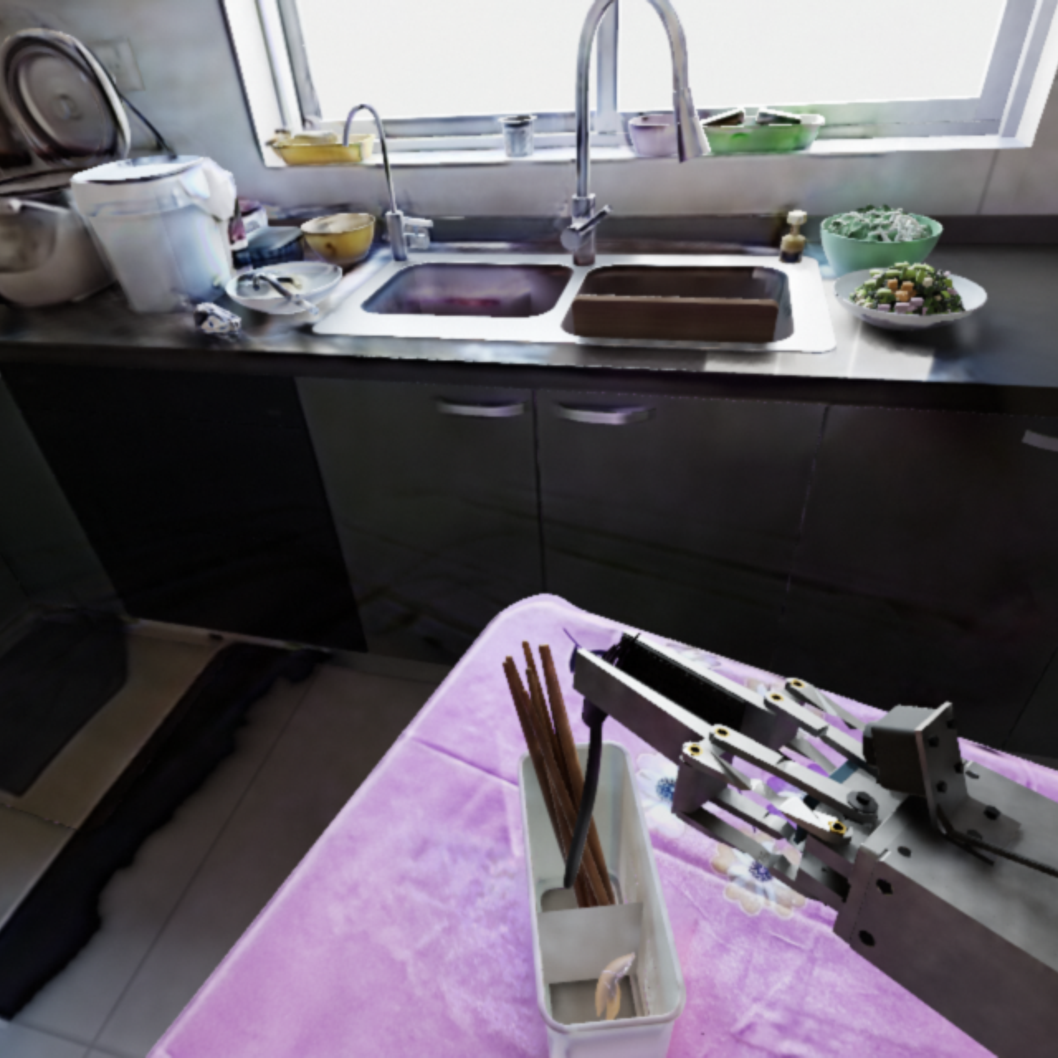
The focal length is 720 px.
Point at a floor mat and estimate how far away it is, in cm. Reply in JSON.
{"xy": [12, 733], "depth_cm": 163.4}
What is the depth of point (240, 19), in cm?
147.5
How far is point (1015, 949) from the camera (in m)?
0.204
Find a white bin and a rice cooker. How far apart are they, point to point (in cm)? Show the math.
White bin: at (190, 252), depth: about 129.3 cm
Rice cooker: at (35, 225), depth: about 131.3 cm
Difference across the image: about 29.7 cm
Depth difference = 131.3 - 129.3 = 2.0 cm
Total distance = sqrt(difference across the image^2 + depth difference^2) = sqrt(29.7^2 + 2.0^2) = 29.8 cm
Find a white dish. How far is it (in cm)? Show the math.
Pixel: (266, 285)
Opposite edges: (225, 288), (335, 288)
Size in the image = 335 - 225 = 110 px
Physical size: about 20.5 cm
Distance from the camera = focal length * physical size / size in the image = 720 * 20.5 / 110 = 134.2 cm
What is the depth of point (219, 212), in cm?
131.9
